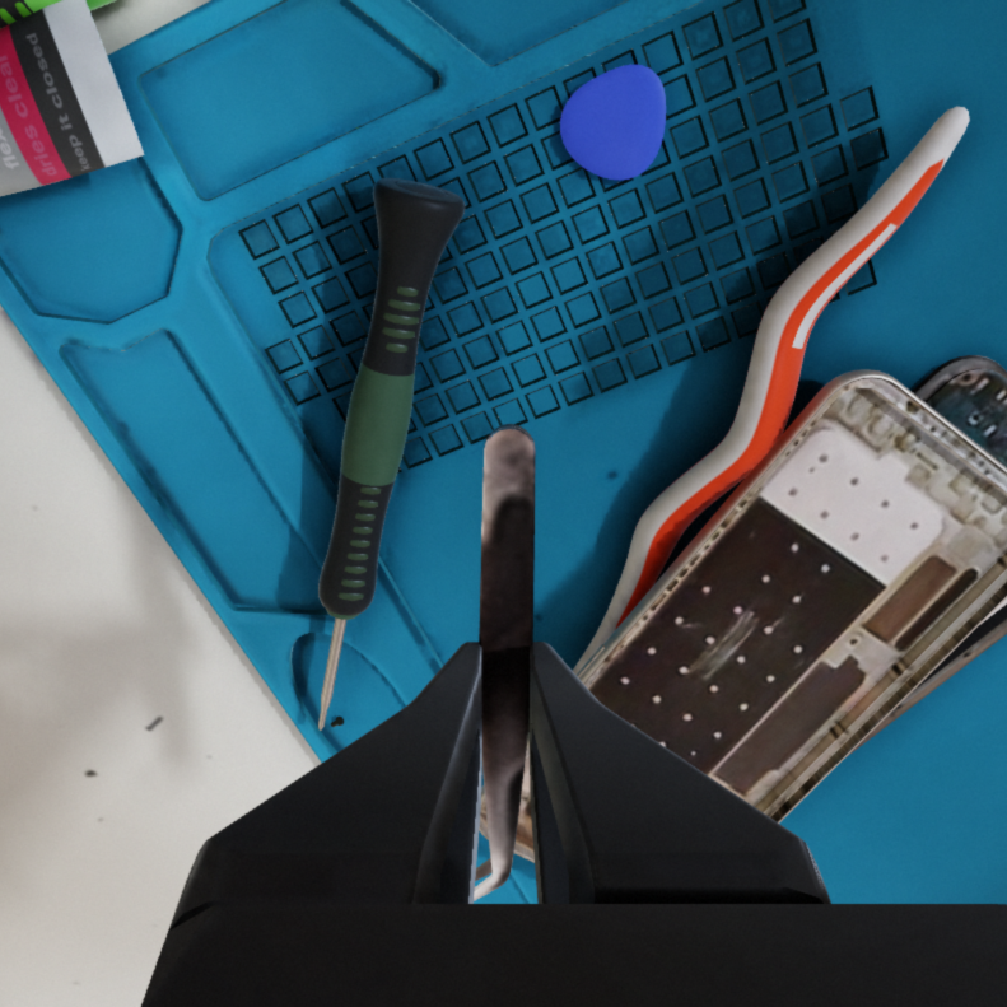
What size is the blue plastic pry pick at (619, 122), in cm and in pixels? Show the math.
True size ≈ 2.1 cm
Edge pixels: (560, 122), (665, 122)
Size in the image = 665 − 560 = 105 px
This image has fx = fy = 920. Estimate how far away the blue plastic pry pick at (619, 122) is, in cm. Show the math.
Distance = focal length × true size / size in the image = 920 × 2.1 / 105 = 18.4 cm
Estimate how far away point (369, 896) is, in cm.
7.2
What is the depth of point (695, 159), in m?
0.183
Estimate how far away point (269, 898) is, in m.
0.072
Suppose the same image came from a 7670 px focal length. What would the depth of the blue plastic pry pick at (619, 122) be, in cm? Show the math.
Distance = focal length × true size / size in the image = 7670 × 2.1 / 105 = 153.4 cm
